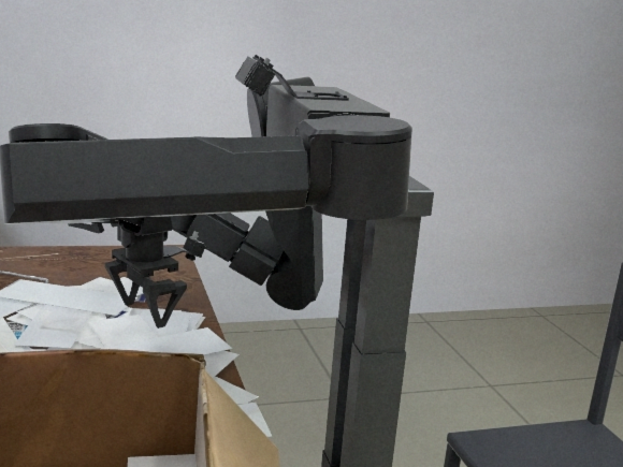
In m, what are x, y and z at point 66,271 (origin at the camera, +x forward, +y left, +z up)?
(1.676, 0.543, -0.083)

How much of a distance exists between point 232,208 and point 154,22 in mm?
2163

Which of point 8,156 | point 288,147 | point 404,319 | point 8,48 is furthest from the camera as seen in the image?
point 8,48

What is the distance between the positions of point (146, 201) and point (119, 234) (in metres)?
0.353

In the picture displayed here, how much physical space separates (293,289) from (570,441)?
0.760 meters

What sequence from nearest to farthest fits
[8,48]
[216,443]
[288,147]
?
1. [216,443]
2. [288,147]
3. [8,48]

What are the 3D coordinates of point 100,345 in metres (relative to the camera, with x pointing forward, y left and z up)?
(1.317, 0.369, -0.195)

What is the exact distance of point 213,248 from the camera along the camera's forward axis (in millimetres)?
1491

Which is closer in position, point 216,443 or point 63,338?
point 216,443

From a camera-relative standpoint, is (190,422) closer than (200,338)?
Yes

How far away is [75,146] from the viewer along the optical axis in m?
0.817

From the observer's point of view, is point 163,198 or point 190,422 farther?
point 190,422

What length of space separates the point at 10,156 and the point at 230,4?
7.333ft

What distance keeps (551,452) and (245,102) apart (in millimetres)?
1862

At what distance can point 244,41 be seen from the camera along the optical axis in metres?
2.952

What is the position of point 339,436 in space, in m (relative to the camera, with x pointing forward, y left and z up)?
(1.322, -0.050, -0.356)

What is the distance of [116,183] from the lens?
0.826 meters

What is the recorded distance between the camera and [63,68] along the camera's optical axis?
9.190 ft

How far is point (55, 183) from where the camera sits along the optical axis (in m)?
0.812

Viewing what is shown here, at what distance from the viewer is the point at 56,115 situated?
9.328ft

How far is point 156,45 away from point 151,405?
7.154 feet

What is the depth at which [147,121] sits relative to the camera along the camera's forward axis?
294.3 centimetres

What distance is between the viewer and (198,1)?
286.1 cm
